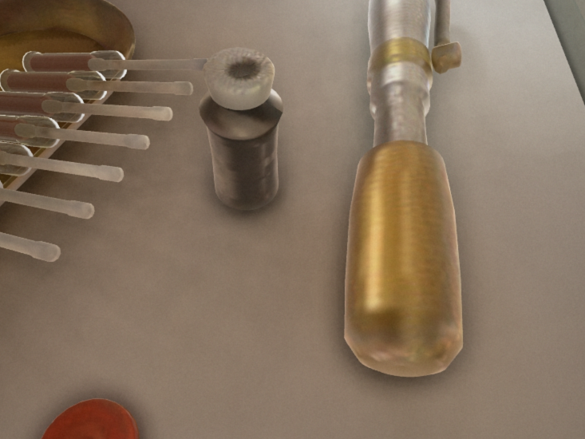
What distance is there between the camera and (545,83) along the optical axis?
178 mm

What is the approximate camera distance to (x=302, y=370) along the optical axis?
0.105 m

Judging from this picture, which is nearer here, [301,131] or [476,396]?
[476,396]

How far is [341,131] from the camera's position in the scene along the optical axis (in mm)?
155

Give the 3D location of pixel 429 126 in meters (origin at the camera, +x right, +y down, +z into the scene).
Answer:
(0.054, -0.037, 0.159)

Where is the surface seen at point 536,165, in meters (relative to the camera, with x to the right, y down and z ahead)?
(0.091, -0.020, 0.150)

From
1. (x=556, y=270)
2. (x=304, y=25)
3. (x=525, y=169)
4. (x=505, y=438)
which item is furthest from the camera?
(x=304, y=25)

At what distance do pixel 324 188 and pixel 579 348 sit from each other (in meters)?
0.087

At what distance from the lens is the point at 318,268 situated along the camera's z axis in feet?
0.398

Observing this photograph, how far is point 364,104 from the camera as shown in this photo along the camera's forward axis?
0.164 m

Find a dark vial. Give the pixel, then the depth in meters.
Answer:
(244, 177), 0.117 meters

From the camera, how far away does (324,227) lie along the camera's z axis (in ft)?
0.425

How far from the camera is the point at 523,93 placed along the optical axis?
0.173 meters

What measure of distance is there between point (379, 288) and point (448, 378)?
37 mm

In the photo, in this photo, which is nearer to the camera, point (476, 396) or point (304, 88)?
point (476, 396)

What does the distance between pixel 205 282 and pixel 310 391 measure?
4.1 centimetres

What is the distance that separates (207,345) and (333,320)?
35mm

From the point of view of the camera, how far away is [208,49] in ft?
0.588
